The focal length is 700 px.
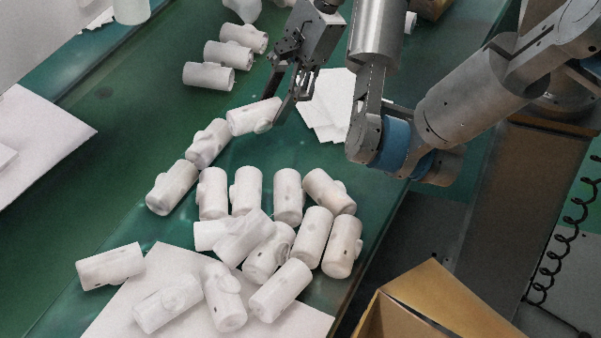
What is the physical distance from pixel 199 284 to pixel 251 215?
124mm

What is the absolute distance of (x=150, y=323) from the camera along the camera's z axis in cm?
94.2

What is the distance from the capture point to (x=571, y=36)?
1.906 ft

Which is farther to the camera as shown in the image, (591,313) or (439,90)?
(591,313)

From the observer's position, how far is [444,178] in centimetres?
87.9

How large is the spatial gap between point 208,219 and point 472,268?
55.4 cm

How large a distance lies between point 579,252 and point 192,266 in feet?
3.268

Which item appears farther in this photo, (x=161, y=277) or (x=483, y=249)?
(x=483, y=249)

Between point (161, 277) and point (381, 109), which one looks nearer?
point (381, 109)

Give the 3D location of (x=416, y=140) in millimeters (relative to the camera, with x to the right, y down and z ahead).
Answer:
(139, -34, 834)

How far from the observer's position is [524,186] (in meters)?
1.163

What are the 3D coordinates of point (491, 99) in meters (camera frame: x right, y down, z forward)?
(0.188, -0.068, 0.685)

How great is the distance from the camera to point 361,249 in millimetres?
1046

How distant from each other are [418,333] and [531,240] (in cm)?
37.7

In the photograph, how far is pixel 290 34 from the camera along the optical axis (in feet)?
3.566

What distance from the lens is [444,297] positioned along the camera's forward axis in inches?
42.08

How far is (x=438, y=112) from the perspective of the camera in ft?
2.458
